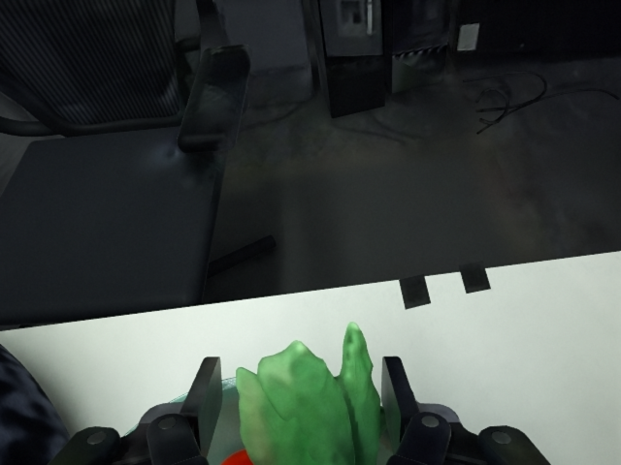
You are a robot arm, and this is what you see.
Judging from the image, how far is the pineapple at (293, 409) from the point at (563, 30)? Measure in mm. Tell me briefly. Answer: Roughly 1902 mm.
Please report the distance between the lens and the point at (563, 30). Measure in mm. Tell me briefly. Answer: 1629 mm, roughly.
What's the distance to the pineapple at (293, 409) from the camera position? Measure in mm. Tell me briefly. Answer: Roughly 150 mm.
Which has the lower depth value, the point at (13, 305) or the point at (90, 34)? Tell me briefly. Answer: The point at (13, 305), by the look of it.
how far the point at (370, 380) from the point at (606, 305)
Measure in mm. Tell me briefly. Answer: Looks like 214 mm.
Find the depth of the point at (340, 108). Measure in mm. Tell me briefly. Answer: The depth is 1601 mm.
